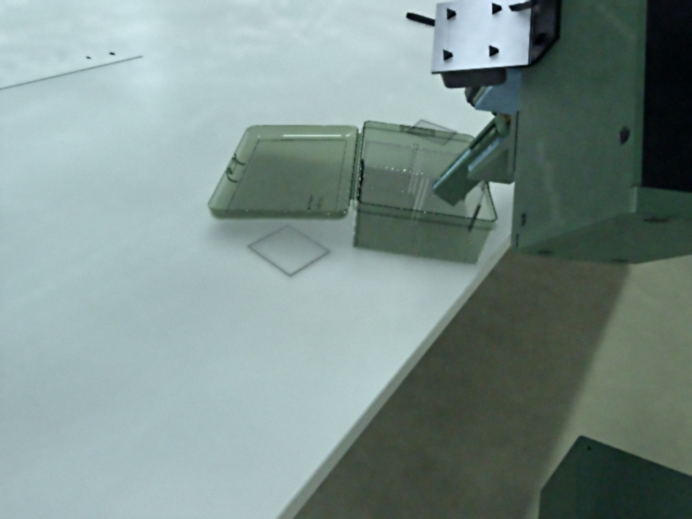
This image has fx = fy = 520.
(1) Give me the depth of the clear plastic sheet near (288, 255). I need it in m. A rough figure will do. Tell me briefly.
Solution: The camera is 0.42 m from the clear plastic sheet near (288, 255).
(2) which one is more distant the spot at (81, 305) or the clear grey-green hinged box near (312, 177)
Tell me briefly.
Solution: Probably the clear grey-green hinged box near (312, 177).
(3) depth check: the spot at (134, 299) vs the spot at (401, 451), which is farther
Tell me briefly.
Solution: The spot at (401, 451) is more distant.
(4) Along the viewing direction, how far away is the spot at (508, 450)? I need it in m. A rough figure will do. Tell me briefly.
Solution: Roughly 1.17 m from the viewpoint.
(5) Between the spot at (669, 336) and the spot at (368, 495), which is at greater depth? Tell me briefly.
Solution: The spot at (669, 336) is farther.
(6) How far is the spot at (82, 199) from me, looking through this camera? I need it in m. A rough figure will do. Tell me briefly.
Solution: The camera is 0.45 m from the spot at (82, 199).
